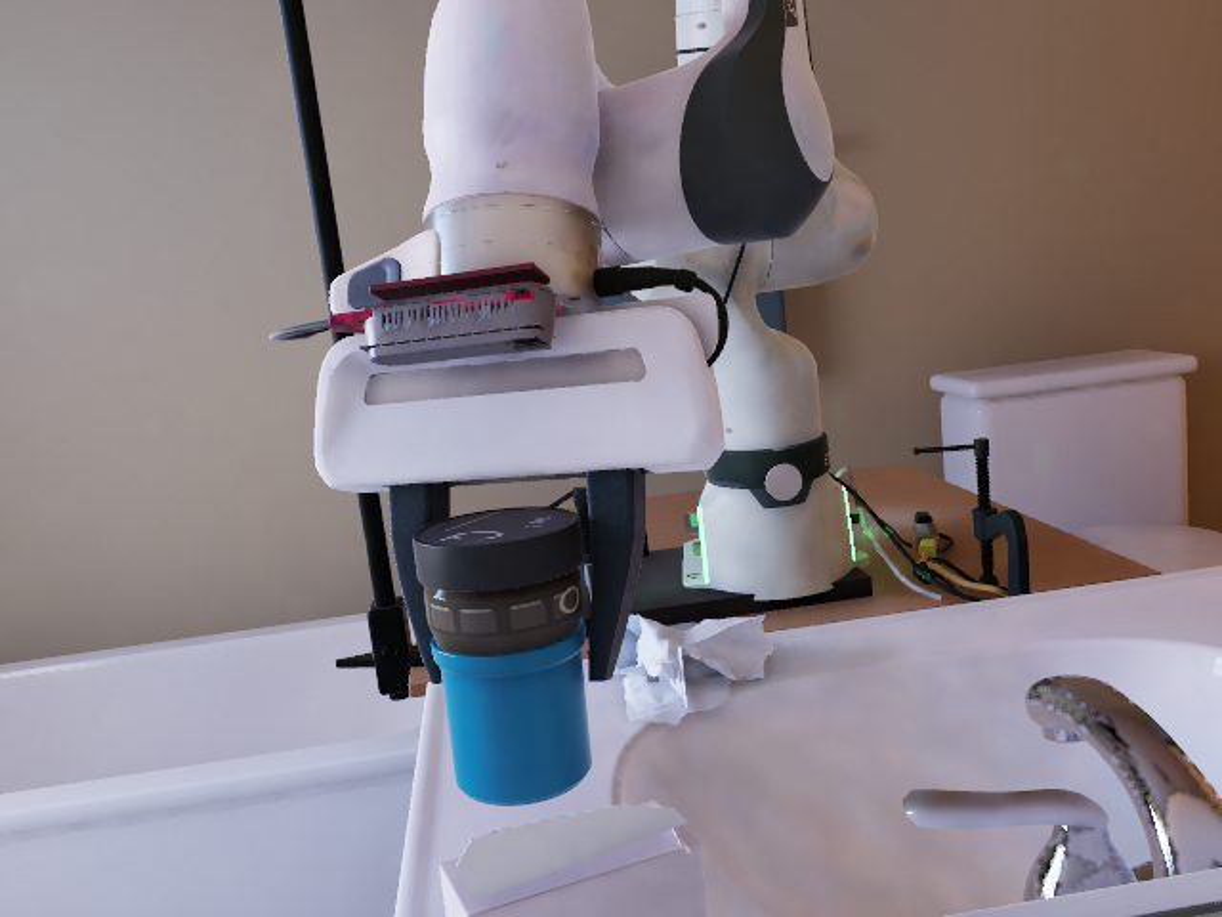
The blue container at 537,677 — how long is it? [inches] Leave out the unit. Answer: 4
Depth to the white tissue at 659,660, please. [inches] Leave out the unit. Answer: 28
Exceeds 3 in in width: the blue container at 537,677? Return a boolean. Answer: False
